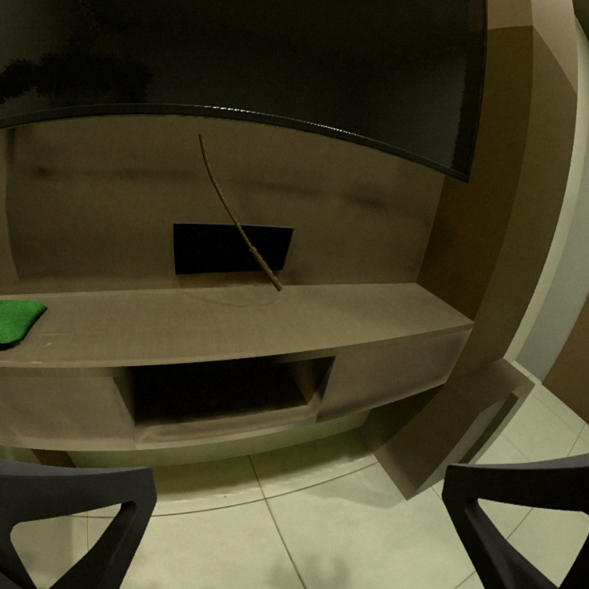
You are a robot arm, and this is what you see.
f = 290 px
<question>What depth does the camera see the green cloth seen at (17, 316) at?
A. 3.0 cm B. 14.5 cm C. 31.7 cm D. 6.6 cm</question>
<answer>C</answer>
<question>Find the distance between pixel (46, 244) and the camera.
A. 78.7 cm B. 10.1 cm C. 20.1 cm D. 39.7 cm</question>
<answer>D</answer>
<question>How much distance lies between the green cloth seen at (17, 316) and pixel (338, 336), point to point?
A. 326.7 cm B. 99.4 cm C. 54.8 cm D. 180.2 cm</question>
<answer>C</answer>
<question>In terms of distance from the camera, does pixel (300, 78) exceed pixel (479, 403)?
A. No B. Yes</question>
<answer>A</answer>
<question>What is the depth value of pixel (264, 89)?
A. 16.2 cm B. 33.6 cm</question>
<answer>B</answer>
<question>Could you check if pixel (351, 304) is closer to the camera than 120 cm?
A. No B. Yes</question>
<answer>B</answer>
